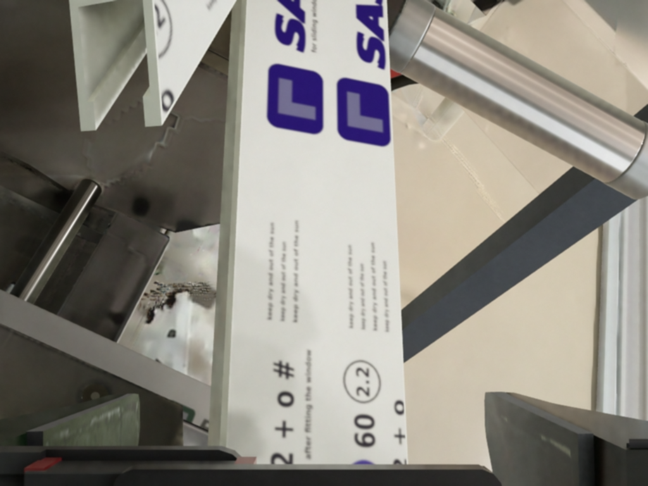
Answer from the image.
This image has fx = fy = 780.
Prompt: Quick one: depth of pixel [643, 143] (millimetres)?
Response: Roughly 350 mm.

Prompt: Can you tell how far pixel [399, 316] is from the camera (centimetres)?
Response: Roughly 24.8 cm.

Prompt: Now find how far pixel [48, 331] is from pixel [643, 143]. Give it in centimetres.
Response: Roughly 30.5 cm.

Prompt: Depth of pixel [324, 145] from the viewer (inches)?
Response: Roughly 10.4 in.

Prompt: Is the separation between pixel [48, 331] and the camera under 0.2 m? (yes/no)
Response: No.

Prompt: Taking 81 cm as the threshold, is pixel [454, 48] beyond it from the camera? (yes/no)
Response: No.

